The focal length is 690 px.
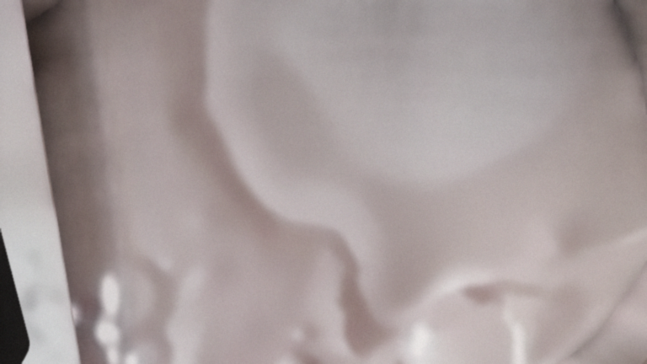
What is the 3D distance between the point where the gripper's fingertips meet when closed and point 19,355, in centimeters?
3.7

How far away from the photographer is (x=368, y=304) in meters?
0.20

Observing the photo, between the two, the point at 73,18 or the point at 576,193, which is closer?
the point at 73,18

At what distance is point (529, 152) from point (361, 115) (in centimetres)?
5.0

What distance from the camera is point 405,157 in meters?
0.19

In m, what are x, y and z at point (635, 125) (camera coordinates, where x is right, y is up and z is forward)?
(0.090, 0.016, 0.197)

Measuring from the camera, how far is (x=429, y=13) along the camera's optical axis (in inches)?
7.22

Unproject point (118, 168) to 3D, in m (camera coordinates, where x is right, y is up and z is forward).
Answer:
(-0.054, 0.003, 0.182)

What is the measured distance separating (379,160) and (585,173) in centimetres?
6.1

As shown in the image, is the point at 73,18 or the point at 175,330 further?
the point at 175,330

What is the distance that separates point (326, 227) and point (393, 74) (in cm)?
4.6

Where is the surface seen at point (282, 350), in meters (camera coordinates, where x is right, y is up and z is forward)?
(-0.012, -0.048, 0.198)

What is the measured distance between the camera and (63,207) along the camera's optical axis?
0.18 meters

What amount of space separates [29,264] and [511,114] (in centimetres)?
13.1

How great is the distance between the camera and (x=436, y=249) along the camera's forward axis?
0.644 ft

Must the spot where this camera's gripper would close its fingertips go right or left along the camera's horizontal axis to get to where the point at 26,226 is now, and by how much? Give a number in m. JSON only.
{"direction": "left", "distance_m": 0.073}

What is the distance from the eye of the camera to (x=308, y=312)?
0.20 metres

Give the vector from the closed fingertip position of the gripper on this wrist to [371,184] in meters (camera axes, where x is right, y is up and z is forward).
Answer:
(0.010, 0.003, 0.114)

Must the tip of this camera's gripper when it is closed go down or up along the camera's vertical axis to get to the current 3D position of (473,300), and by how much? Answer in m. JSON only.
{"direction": "down", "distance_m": 0.031}

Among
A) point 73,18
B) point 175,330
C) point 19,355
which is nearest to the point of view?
point 19,355

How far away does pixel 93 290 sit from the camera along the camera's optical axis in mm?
189

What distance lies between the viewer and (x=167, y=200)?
0.607 ft

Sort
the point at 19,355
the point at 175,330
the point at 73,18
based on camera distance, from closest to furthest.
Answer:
the point at 19,355 < the point at 73,18 < the point at 175,330

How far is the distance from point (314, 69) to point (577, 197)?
8.5 centimetres

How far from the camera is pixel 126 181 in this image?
0.600 ft

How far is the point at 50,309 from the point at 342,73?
0.310 ft

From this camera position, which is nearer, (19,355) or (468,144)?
(19,355)
